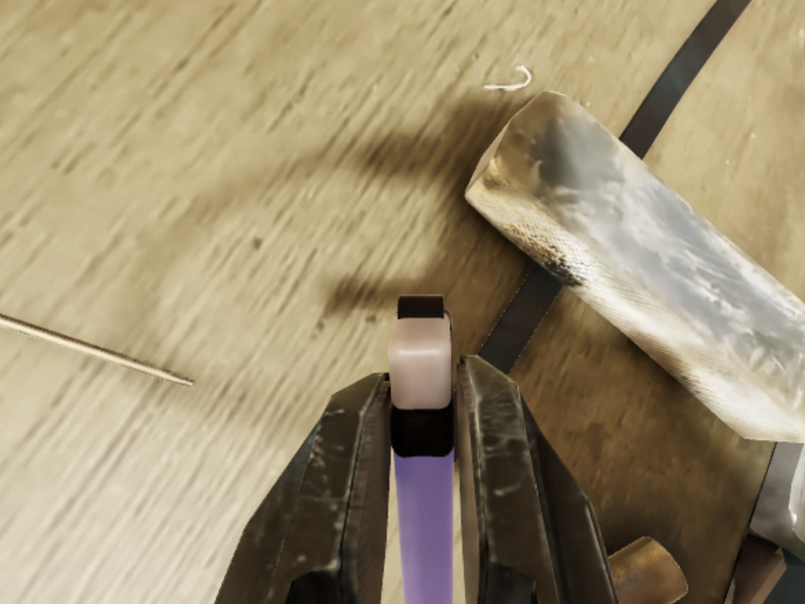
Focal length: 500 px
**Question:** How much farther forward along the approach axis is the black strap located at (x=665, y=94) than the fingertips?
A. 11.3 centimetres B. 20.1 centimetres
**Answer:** B. 20.1 centimetres

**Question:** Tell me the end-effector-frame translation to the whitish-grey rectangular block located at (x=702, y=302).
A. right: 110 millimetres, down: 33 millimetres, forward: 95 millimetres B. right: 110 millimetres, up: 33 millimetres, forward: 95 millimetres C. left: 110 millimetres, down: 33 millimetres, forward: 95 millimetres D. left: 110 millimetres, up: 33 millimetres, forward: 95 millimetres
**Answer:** A. right: 110 millimetres, down: 33 millimetres, forward: 95 millimetres

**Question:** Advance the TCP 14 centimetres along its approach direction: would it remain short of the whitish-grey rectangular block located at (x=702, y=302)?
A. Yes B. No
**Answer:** B. No

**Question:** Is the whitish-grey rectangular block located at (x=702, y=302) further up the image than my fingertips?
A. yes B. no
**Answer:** A. yes

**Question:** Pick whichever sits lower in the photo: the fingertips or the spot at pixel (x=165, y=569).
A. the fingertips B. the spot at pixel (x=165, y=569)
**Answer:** B. the spot at pixel (x=165, y=569)

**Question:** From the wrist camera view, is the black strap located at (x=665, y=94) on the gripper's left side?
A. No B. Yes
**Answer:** A. No

